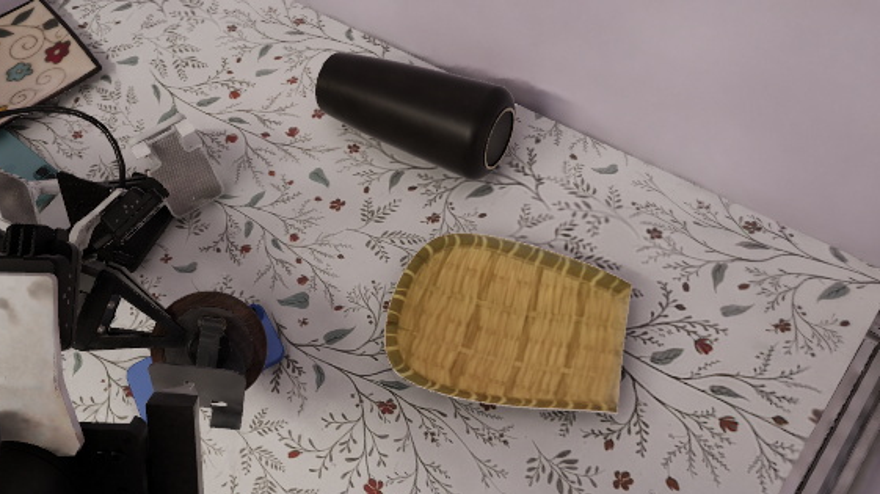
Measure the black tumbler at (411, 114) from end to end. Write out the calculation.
Actual size: about 22.2 cm
Endpoints: (315, 90), (511, 139)
Size in pixels = sqrt((511 - 315)^2 + (139 - 90)^2) = 202 px
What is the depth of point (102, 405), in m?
0.648
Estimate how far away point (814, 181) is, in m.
0.602
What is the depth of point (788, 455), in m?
0.552
